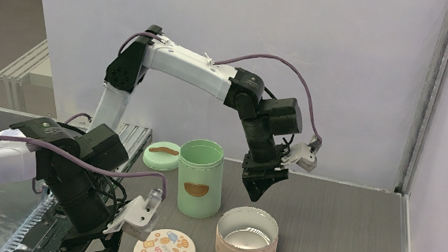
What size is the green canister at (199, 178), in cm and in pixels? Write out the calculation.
True size ≈ 18.6 cm
Endpoints: (199, 217), (201, 139)
Size in pixels = sqrt((201 - 199)^2 + (217 - 139)^2) = 78 px
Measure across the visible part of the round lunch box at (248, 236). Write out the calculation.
True size ≈ 13.4 cm
Endpoints: (216, 236), (278, 236)
Size in pixels = 278 - 216 = 62 px
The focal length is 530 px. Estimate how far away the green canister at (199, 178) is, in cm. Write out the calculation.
Distance = focal length * true size / size in pixels = 530 * 18.6 / 78 = 126.4 cm
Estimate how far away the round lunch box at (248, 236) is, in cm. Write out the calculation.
Distance = focal length * true size / size in pixels = 530 * 13.4 / 62 = 114.5 cm
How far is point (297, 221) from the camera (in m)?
1.290
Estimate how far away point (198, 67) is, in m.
1.040
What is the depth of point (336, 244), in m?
1.235
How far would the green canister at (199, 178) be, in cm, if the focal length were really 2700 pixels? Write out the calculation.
Distance = focal length * true size / size in pixels = 2700 * 18.6 / 78 = 643.8 cm
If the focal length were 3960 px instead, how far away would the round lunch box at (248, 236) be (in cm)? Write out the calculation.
Distance = focal length * true size / size in pixels = 3960 * 13.4 / 62 = 855.9 cm
